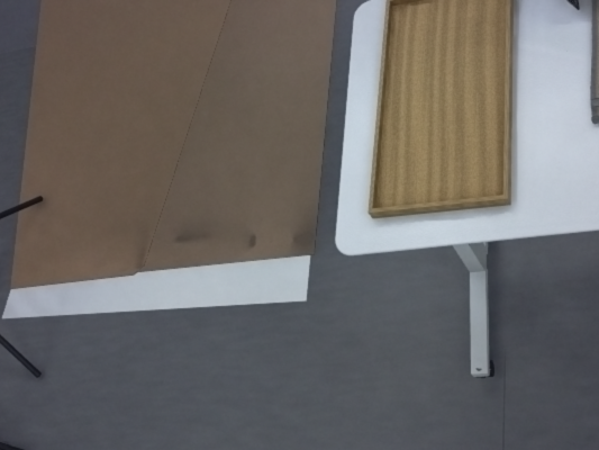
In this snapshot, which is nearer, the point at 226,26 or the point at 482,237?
the point at 482,237

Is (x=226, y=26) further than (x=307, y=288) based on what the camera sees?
Yes

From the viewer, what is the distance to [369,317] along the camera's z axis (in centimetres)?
258.3

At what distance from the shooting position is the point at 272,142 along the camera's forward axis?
298.3 cm

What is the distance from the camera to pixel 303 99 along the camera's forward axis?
300.7 cm

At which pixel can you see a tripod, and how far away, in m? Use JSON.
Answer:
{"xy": [27, 365], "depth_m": 2.937}

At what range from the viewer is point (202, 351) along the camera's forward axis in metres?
2.755

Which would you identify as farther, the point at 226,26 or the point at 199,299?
the point at 226,26

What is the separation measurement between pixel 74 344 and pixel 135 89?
3.060 ft

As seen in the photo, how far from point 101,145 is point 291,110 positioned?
0.716 metres

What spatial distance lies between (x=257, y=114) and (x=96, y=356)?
91.0 centimetres

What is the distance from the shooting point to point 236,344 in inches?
107.03

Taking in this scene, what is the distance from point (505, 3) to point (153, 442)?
156.7cm

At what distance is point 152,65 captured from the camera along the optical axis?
3.354m

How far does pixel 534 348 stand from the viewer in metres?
2.358

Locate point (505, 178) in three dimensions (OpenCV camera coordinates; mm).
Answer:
(362, -82, 1666)

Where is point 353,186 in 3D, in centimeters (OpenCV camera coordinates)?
(10.4, -7.5, 182.5)

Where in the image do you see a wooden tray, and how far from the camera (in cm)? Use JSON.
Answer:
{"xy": [508, 80], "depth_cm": 175.4}

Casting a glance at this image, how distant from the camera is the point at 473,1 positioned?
6.211 feet
